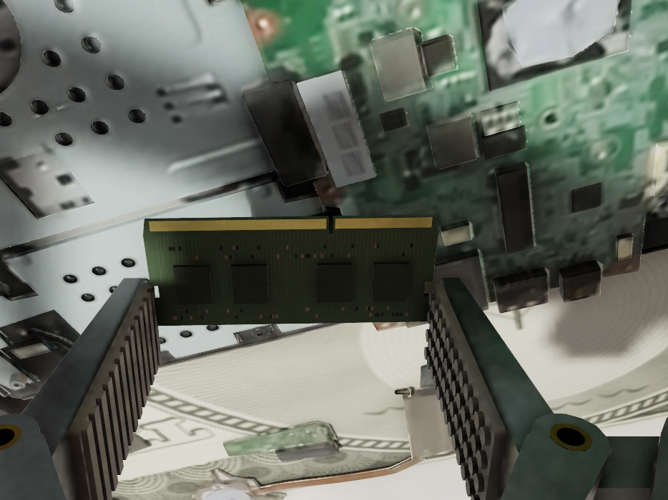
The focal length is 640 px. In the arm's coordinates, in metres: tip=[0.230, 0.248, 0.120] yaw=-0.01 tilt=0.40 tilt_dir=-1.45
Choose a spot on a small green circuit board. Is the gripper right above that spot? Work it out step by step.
Small green circuit board: pixel (308, 444)
Spot straight below the gripper: (287, 218)
Offset right in the picture ≈ 0.009 m
Offset up in the picture ≈ -0.173 m
Picture right, in the arm's axes = (cos(yaw), sin(yaw)) = (cos(-0.01), sin(-0.01)) = (1.000, -0.010)
Picture up, in the arm's axes = (-sin(yaw), cos(yaw)) = (0.010, 1.000)
Move = offset right · picture right + offset up · picture up = 0.009 · (1.000, -0.010) + (-0.173) · (0.010, 1.000) = (0.007, -0.173) m
New position = tip + move = (0.230, 0.248) + (0.007, -0.173) = (0.237, 0.075) m
Distance to move = √(0.007² + (-0.173)²) = 0.173 m
Lined up (within 0.02 m)? 0.173 ≥ 0.02, so no
